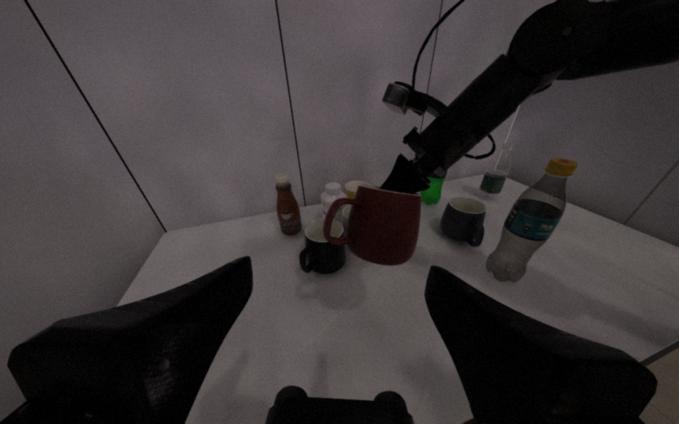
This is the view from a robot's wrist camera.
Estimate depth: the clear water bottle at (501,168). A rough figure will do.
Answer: 62cm.
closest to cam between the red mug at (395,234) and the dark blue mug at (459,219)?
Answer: The red mug.
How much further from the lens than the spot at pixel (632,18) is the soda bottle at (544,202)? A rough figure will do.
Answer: 15cm.
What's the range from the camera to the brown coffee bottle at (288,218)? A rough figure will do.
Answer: 53cm.
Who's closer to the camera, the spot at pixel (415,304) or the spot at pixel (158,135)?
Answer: The spot at pixel (415,304).
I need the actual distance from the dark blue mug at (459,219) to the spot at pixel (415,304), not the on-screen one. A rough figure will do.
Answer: 23cm.
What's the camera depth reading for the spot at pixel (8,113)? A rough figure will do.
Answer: 31cm.
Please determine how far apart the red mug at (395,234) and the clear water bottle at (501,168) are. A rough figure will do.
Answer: 59cm.
